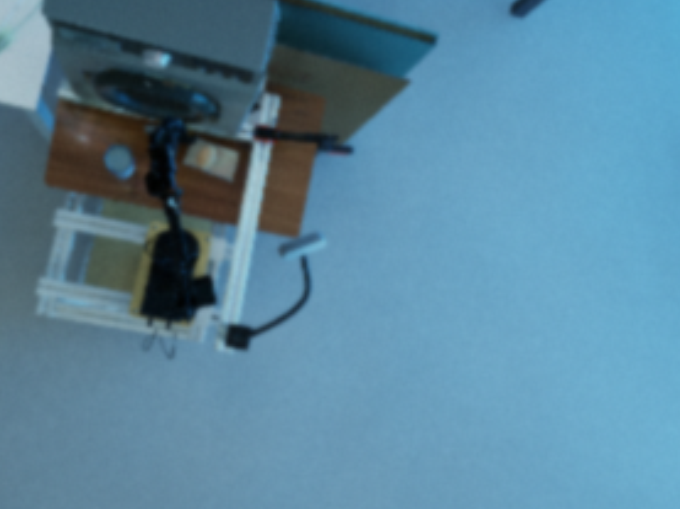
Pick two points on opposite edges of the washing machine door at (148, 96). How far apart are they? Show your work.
Actual span ~ 26.5 cm
Edge pixels: (88, 81), (220, 114)
Span in pixels = sqrt((220 - 88)**2 + (114 - 81)**2) = 136 px
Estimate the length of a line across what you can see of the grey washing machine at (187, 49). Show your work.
Actual span ~ 39.0 cm
Edge pixels: (42, 8), (267, 72)
Span in pixels = sqrt((267 - 42)**2 + (72 - 8)**2) = 234 px
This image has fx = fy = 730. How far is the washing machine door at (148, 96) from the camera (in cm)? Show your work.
Distance = focal length * actual span / span in pixels = 730 * 26.5 / 136 = 142.2 cm
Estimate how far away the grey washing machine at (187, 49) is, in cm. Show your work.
Distance = focal length * actual span / span in pixels = 730 * 39.0 / 234 = 121.7 cm
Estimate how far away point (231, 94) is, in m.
1.438
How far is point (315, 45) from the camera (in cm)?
188.8
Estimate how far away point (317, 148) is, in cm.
186.1
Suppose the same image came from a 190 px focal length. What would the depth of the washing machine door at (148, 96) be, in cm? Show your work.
Distance = focal length * actual span / span in pixels = 190 * 26.5 / 136 = 37.0 cm
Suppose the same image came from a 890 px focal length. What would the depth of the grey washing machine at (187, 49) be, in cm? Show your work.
Distance = focal length * actual span / span in pixels = 890 * 39.0 / 234 = 148.3 cm
